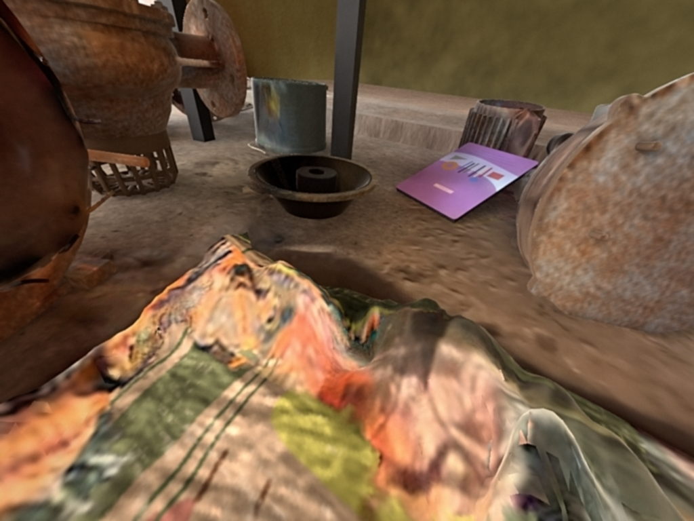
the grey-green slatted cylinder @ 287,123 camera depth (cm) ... 70.4
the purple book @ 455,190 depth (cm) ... 51.3
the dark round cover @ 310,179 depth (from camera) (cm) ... 46.6
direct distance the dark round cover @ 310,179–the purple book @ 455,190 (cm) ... 29.3
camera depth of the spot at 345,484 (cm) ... 15.8
